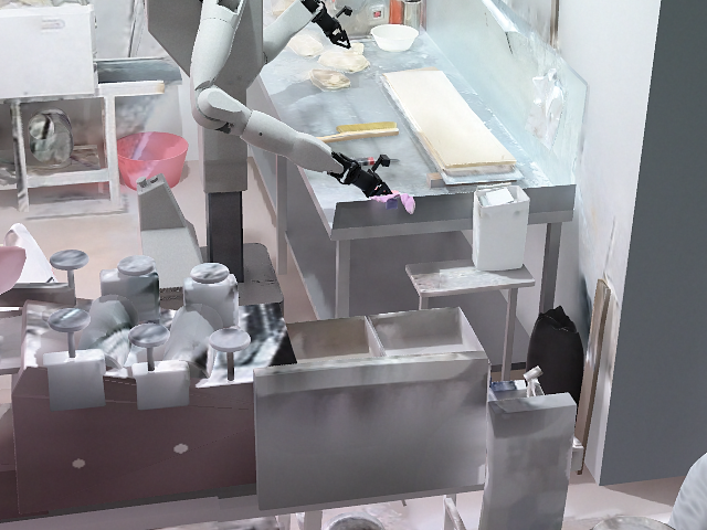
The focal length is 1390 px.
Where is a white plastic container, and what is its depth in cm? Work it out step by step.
Location: (491, 222)
Edge pixels: (472, 228), (526, 228)
Size in pixels = 526 - 472 = 54 px
Real size ≈ 16.8 cm
Depth = focal length × real size / size in pixels = 1390 × 16.8 / 54 = 432.4 cm
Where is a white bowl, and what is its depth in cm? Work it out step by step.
Location: (388, 36)
Edge pixels: (374, 38), (415, 38)
Size in pixels = 415 - 374 = 41 px
Real size ≈ 16.8 cm
Depth = focal length × real size / size in pixels = 1390 × 16.8 / 41 = 569.6 cm
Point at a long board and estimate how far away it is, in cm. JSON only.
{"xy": [466, 178], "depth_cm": 459.8}
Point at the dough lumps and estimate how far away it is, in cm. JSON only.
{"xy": [305, 70], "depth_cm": 551.5}
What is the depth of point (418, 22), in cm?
596.1
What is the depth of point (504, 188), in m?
4.387
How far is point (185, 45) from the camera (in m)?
4.647
